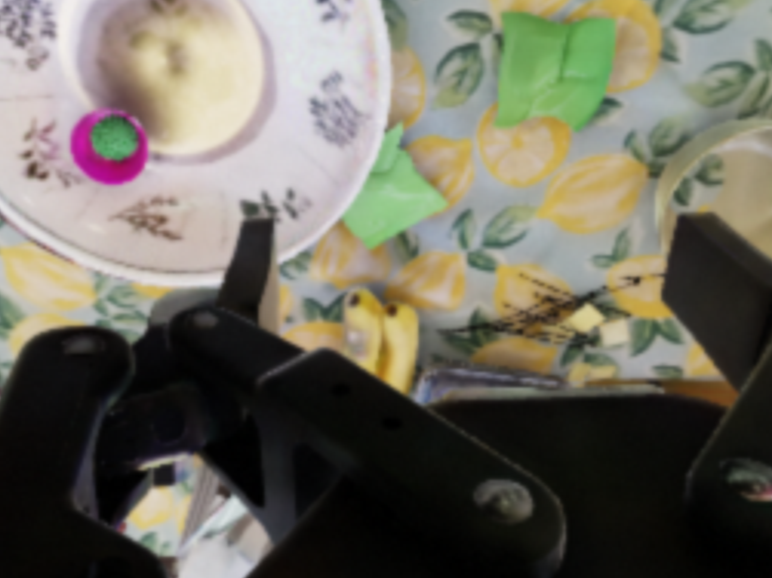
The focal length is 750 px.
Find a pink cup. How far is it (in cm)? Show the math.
Pixel: (78, 133)
Edges: (70, 146), (147, 146)
Apparent size = 147 - 70 = 77 px
True size ~ 5.9 cm
Depth = focal length * true size / apparent size = 750 * 5.9 / 77 = 57.5 cm
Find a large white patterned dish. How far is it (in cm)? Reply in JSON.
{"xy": [256, 59], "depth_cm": 57.0}
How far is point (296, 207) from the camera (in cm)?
59.5
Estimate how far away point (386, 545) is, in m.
0.08
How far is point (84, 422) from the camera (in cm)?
9.5
